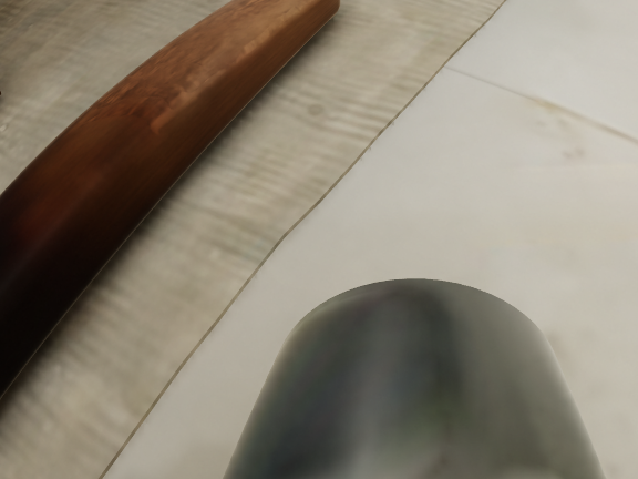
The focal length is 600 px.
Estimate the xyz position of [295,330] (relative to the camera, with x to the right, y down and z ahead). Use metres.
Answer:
(-0.004, 0.014, 0.094)

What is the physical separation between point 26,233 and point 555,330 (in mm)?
169

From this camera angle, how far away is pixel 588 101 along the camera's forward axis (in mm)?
223

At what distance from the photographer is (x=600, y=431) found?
0.494 ft

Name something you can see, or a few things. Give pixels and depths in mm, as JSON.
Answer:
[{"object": "small dark cup", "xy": [354, 448], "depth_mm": 58}, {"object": "curved reddish-brown bar", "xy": [67, 242], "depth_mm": 181}]

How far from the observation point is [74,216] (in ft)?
0.60

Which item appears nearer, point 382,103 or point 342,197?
point 342,197

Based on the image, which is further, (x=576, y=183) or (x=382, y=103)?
(x=382, y=103)

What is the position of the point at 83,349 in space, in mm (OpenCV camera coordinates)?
(-82, 35, 192)

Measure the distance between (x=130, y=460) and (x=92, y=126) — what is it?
4.39 inches

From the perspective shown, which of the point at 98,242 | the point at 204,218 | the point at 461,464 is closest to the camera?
the point at 461,464

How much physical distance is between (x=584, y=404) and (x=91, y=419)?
153 mm

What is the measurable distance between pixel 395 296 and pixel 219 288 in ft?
0.39

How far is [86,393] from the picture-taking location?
0.600 ft

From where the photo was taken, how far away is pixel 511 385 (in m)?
0.07

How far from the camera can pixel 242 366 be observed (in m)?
0.18

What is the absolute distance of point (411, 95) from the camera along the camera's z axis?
0.765ft

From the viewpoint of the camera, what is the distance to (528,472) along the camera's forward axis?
0.177 ft
